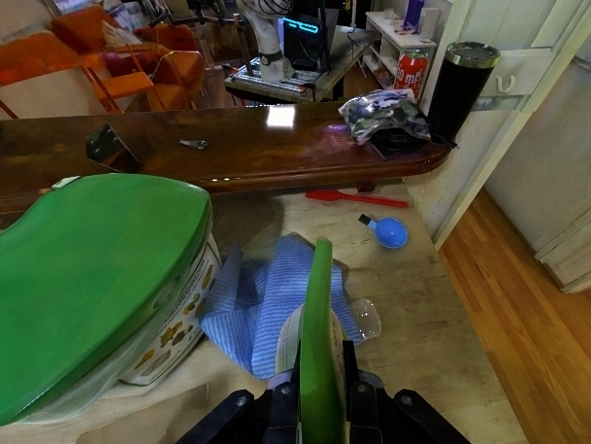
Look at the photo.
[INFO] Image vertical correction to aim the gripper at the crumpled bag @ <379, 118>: Up
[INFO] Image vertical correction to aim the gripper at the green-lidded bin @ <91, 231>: Up
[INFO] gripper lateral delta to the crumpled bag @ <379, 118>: 9.5 cm to the right
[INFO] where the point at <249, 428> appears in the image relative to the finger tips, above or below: Below
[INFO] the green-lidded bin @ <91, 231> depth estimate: 28.3 cm
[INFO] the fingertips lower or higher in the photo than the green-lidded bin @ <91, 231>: Lower
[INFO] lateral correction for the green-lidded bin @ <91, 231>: 27.3 cm to the left
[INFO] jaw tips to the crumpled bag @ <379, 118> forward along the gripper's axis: 33.4 cm
